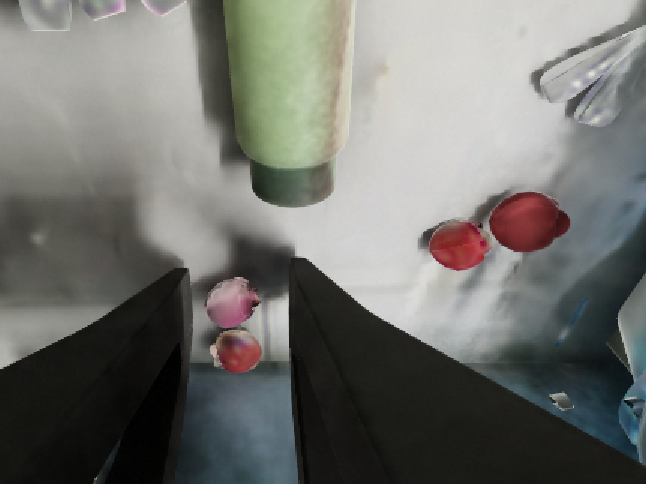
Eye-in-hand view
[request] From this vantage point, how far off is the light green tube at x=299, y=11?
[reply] Around 2 inches
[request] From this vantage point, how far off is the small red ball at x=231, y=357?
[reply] Around 4 inches
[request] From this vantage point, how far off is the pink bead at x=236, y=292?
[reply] Around 4 inches
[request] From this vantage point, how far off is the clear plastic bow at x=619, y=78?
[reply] Around 3 inches
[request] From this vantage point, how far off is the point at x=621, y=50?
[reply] Around 3 inches
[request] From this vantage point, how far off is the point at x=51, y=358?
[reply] Around 2 inches
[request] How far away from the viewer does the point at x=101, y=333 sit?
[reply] Around 2 inches
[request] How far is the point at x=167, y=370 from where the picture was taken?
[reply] Around 3 inches
